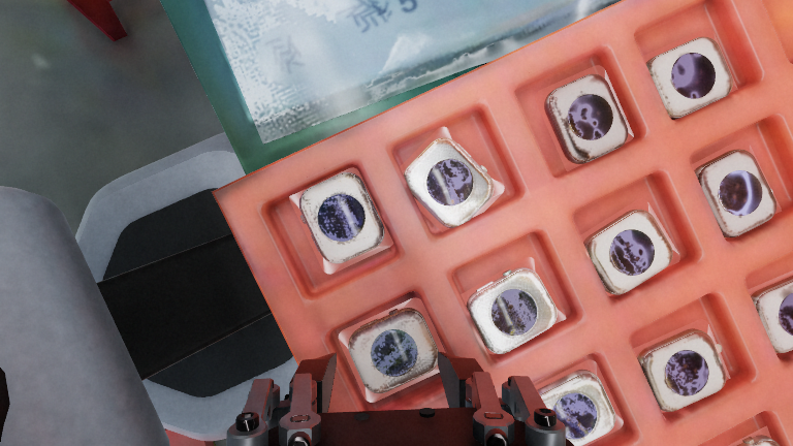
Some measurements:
Tell me if the tool tip is pointed at pixel (414, 243) with no more than 3 cm of miss.
A) Yes
B) No
B)
Is the watch @ (328, 212) positioned less than 4.1 cm from the arm's fingertips?
A) Yes
B) No
B)
What's the move from fingertips to the red tray @ (516, 131), per gripper axis?
A) right by 7.1 cm / down by 12.1 cm / forward by 0.8 cm
B) left by 7.1 cm / up by 12.1 cm / forward by 0.8 cm
C) right by 7.1 cm / up by 12.1 cm / forward by 0.8 cm
D) left by 7.1 cm / down by 12.1 cm / forward by 0.8 cm
C)
Shift the hand to face pixel (246, 31): how much over and up or down?
A) left by 8.3 cm / up by 18.4 cm
B) right by 8.3 cm / up by 18.4 cm
C) left by 8.3 cm / down by 18.4 cm
D) right by 8.3 cm / down by 18.4 cm
A)
Current distance from fingertips to pixel (386, 65)?
A) 7.8 cm
B) 3.6 cm
C) 1.7 cm
D) 16.8 cm
D)
